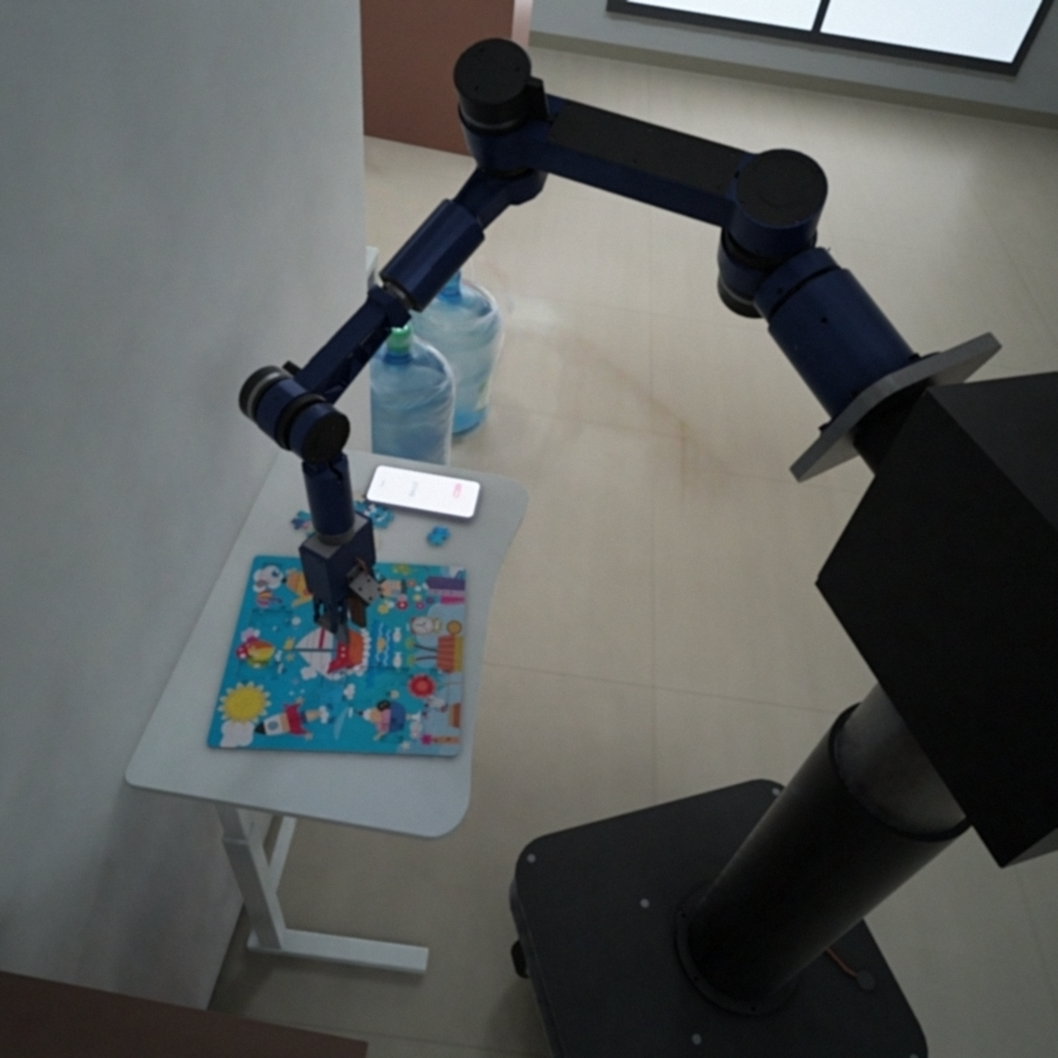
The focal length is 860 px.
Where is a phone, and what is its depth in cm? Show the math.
Location: (436, 493)
Edges: (370, 484), (477, 502)
Span in the image = √((477 - 370)² + (502 - 484)²) = 109 px
Real span ≈ 17.0 cm
Distance = focal length × real span / span in the image = 860 × 17.0 / 109 = 134.1 cm
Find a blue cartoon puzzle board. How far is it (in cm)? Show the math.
Location: (405, 705)
Edges: (229, 651), (461, 660)
Span in the image = √((461 - 229)² + (660 - 651)²) = 232 px
Real span ≈ 30.3 cm
Distance = focal length × real span / span in the image = 860 × 30.3 / 232 = 112.3 cm
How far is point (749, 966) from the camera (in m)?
1.171
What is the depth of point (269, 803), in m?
1.002
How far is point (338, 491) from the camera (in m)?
0.895
